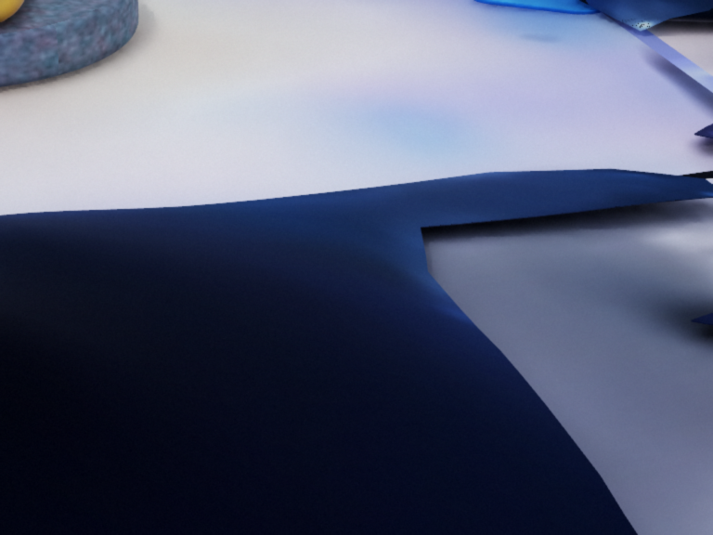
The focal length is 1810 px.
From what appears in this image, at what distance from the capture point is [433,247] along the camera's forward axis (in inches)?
23.45

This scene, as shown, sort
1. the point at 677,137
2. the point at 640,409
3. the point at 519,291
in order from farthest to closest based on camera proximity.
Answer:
the point at 677,137, the point at 519,291, the point at 640,409

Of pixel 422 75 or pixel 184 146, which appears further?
pixel 422 75

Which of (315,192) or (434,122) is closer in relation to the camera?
(315,192)

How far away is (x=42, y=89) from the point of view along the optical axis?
28.08 inches

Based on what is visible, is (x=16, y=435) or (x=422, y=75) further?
(x=422, y=75)

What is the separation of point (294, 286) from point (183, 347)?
66 millimetres

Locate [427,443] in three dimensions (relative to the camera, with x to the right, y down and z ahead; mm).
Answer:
(17, 43, 443)

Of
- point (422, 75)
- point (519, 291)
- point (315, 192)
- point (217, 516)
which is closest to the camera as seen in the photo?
point (217, 516)

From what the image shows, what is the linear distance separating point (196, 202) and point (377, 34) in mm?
185

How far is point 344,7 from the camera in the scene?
80.8cm

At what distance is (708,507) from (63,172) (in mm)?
281

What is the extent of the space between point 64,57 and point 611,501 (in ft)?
1.209

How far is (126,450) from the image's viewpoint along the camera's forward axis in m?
0.415

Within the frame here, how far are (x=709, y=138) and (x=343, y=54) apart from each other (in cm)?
16.2

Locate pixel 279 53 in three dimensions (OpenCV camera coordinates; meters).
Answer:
(-0.032, -0.089, 0.754)

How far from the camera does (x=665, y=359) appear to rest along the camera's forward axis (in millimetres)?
532

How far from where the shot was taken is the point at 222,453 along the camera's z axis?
1.382 ft

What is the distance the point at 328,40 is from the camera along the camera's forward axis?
2.524 ft

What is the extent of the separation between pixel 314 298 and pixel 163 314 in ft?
0.165

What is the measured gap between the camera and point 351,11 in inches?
31.62

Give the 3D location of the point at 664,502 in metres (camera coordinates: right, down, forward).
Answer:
(0.079, 0.061, 0.465)

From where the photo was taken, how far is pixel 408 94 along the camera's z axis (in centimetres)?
71.6
